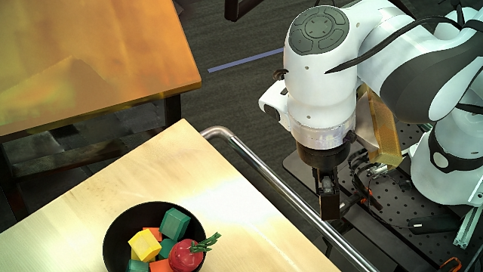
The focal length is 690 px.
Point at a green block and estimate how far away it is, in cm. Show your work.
Location: (170, 226)
Opposite edges: (168, 236), (180, 211)
Span in the image = √((180 − 168)² + (236 − 211)²) = 28 px
True span ≈ 4.7 cm
Distance = focal length × true span ÷ span in the image = 690 × 4.7 ÷ 28 = 115.8 cm
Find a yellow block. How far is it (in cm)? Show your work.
Location: (143, 245)
Opposite edges: (136, 233), (153, 256)
Span in the image = √((153 − 136)² + (256 − 233)²) = 29 px
True span ≈ 5.0 cm
Distance = focal length × true span ÷ span in the image = 690 × 5.0 ÷ 29 = 119.0 cm
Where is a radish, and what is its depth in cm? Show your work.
Location: (182, 257)
Opposite edges: (182, 240), (202, 257)
Span in the image = √((202 − 182)² + (257 − 240)²) = 26 px
True span ≈ 4.4 cm
Distance = focal length × true span ÷ span in the image = 690 × 4.4 ÷ 26 = 116.8 cm
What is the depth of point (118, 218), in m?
1.169
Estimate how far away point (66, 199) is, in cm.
126.2
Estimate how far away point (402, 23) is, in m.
0.813
